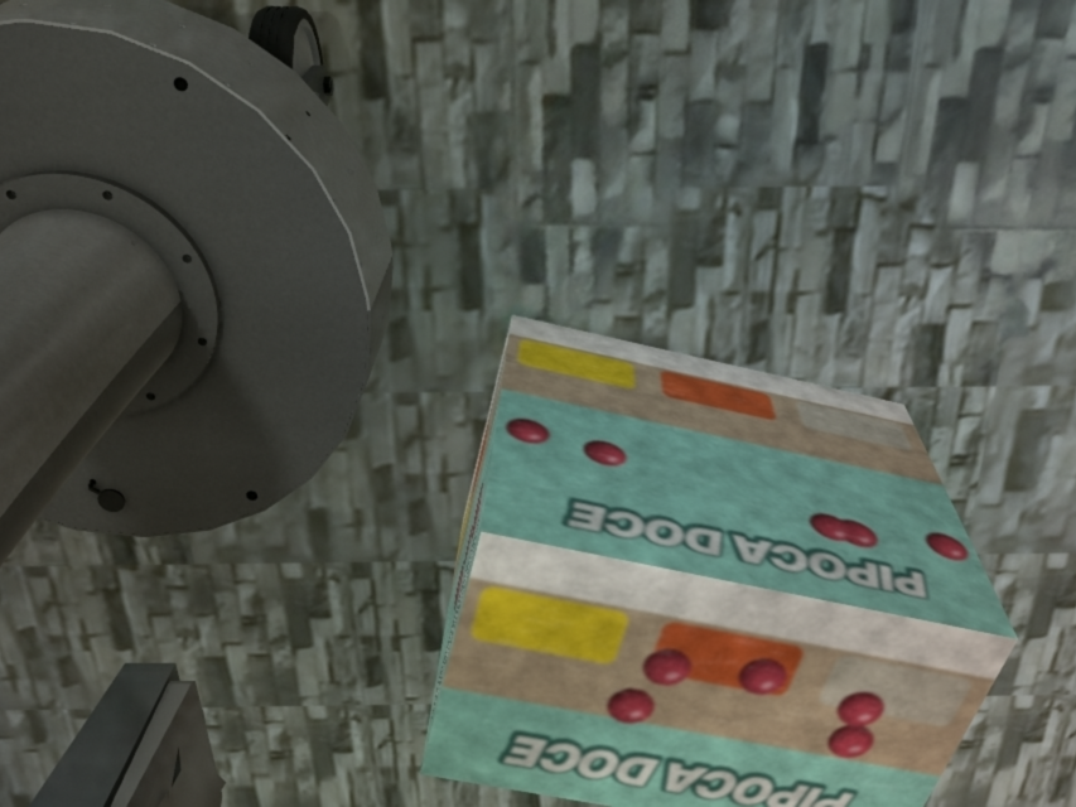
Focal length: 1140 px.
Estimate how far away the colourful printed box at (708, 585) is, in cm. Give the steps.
Real span ~ 56.6 cm
Edge pixels: (459, 543), (1017, 638)
Span in pixels = sqrt((1017 - 459)**2 + (638 - 543)**2) = 566 px
Depth = focal length * real span / span in pixels = 1140 * 56.6 / 566 = 114.0 cm
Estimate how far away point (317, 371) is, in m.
1.140
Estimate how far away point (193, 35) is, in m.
1.048
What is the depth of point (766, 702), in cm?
118.1
